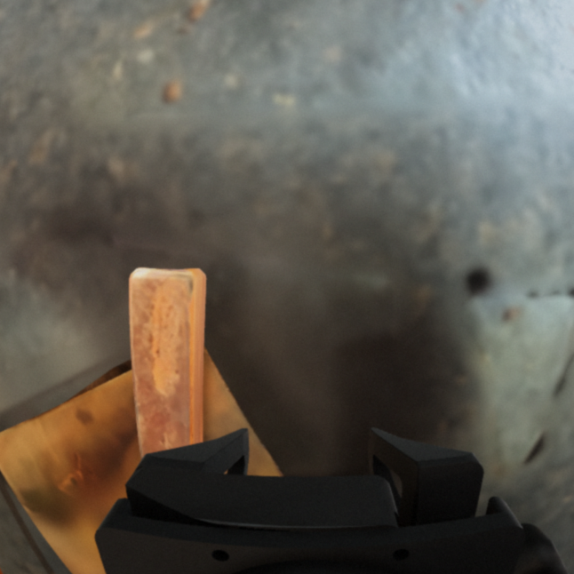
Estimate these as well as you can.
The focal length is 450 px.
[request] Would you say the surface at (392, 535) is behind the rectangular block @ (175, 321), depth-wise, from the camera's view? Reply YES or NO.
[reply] NO
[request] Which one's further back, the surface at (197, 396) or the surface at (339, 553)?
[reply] That's the surface at (197, 396).
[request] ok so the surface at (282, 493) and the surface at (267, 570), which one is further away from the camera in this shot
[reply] I think the surface at (282, 493).
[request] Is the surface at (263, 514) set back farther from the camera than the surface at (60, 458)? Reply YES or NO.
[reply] NO
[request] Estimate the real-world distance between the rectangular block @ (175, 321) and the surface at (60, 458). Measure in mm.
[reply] It's about 168 mm.
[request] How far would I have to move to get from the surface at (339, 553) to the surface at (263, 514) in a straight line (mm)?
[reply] roughly 23 mm
